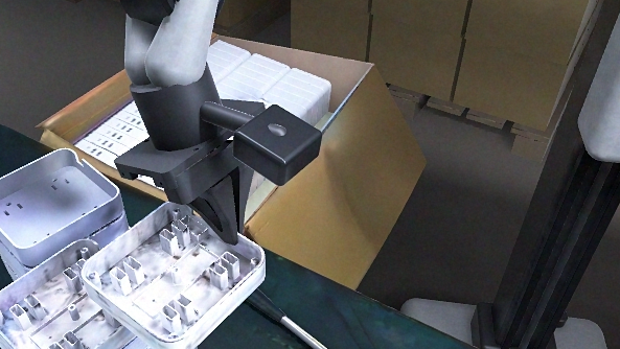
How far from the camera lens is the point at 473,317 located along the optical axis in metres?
1.381

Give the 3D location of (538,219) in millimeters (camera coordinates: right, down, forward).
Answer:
(402, 80, 1063)

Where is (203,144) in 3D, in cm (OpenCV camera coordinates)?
(-7.3, -2.0, 40.6)

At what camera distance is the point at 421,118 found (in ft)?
7.775

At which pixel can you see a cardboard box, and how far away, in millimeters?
(344, 69), 1273 millimeters

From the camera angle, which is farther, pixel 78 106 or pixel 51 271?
pixel 78 106

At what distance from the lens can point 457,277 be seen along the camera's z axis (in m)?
1.773

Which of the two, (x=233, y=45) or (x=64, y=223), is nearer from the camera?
(x=64, y=223)

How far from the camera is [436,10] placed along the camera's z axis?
2.072 m

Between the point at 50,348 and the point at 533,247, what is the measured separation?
864mm

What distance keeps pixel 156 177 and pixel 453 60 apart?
1.914 metres

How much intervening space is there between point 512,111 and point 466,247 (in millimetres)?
588

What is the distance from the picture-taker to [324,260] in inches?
39.37

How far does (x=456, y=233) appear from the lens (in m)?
1.906

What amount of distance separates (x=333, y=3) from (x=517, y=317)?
4.790ft

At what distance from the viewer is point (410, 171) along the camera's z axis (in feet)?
4.011

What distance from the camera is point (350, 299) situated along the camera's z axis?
794 mm

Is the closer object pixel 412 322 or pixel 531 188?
pixel 412 322

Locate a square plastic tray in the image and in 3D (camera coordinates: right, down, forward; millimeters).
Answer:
[191,263], at (-94, 71, 474)
